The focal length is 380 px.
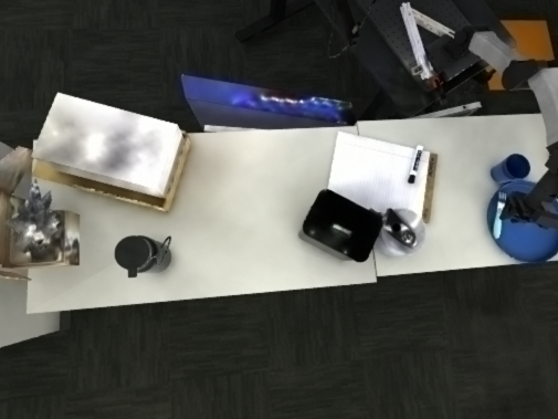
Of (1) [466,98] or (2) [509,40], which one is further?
(1) [466,98]

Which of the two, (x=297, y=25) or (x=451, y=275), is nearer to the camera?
(x=451, y=275)

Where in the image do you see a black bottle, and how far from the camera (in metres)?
(139, 261), 0.799 metres

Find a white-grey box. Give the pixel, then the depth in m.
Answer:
(136, 154), 0.931 m

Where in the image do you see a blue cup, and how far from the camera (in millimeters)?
[520,167], 1093 millimeters

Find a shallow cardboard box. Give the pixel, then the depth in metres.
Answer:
[80, 181], 1.029 metres

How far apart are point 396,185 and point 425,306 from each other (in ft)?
4.193

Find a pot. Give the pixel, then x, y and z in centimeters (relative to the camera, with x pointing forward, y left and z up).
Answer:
[399, 239], at (97.7, -31.2, -7.7)

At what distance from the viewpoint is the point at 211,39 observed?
2282mm

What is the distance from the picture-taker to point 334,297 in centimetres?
208.0

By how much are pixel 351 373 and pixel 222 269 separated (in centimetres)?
133.7

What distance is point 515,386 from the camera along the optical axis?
6.833 feet

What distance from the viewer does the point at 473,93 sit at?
2.374 meters

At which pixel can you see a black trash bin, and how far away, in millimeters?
(347,234), 894 millimeters

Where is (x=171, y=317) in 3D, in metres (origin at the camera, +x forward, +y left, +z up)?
(1.991, 0.560, -0.565)

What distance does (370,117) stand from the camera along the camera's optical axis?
192.0 cm

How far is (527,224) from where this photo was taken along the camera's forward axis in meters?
1.118

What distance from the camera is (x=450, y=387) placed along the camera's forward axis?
2.052 m

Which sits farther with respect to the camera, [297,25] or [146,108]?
[297,25]

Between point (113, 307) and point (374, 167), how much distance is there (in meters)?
1.564

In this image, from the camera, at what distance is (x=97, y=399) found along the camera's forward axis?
189.6 cm

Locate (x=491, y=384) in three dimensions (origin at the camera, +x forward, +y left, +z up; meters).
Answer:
(2.073, -1.160, -0.955)

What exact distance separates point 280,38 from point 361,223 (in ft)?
5.907
